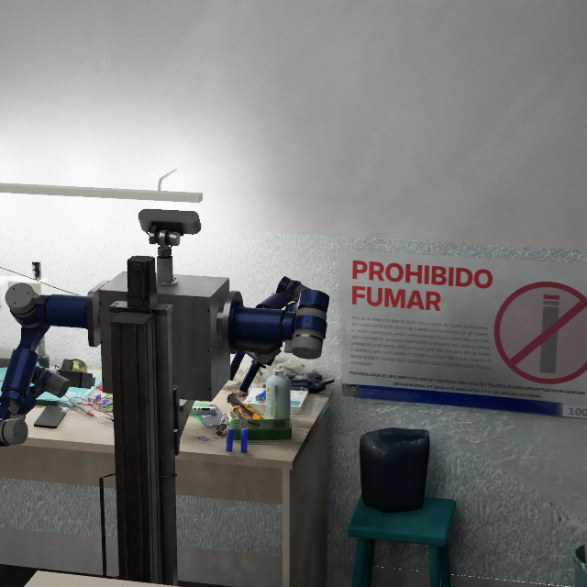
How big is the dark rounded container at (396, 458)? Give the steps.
True size ~ 26.1 cm
Opposite edges: (394, 427), (394, 512)
Apparent size = 512 - 427 = 85 px
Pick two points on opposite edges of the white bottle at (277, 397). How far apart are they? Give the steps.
True size ~ 7.0 cm
Opposite edges: (266, 397), (290, 397)
Apparent size = 290 - 266 = 24 px
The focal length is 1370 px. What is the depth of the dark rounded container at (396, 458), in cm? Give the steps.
Distance = focal length * true size / apparent size = 1370 * 26.1 / 85 = 420.7 cm
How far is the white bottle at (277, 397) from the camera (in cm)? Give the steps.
Distance = focal length * true size / apparent size = 1370 * 7.0 / 24 = 399.6 cm
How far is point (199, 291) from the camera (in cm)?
328.7
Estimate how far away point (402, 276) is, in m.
4.09
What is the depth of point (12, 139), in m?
4.24
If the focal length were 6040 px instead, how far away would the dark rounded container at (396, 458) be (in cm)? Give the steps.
Distance = focal length * true size / apparent size = 6040 * 26.1 / 85 = 1854.6 cm
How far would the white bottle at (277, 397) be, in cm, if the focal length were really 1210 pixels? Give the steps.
Distance = focal length * true size / apparent size = 1210 * 7.0 / 24 = 352.9 cm
